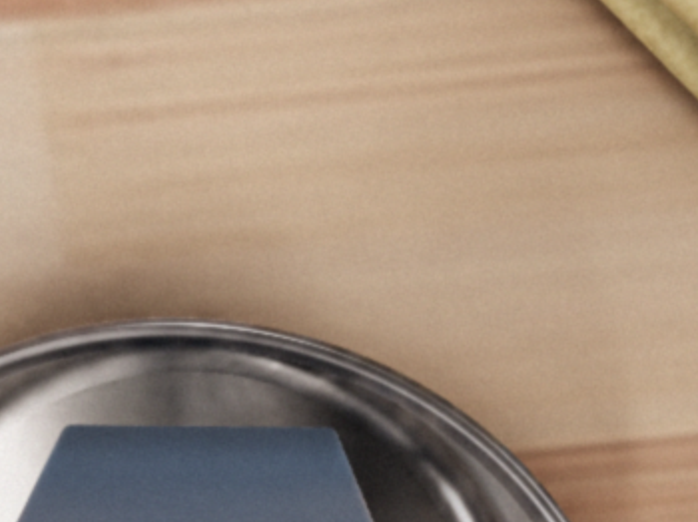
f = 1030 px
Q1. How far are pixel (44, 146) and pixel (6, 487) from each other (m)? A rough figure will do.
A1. About 0.04 m

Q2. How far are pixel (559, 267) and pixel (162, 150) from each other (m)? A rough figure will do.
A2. About 0.05 m

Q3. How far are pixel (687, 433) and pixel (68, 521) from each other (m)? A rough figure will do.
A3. About 0.09 m

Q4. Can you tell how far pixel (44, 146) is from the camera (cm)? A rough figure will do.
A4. About 12 cm

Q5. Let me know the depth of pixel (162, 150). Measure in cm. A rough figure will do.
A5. About 13 cm

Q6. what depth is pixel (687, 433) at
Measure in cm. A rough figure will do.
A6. About 14 cm

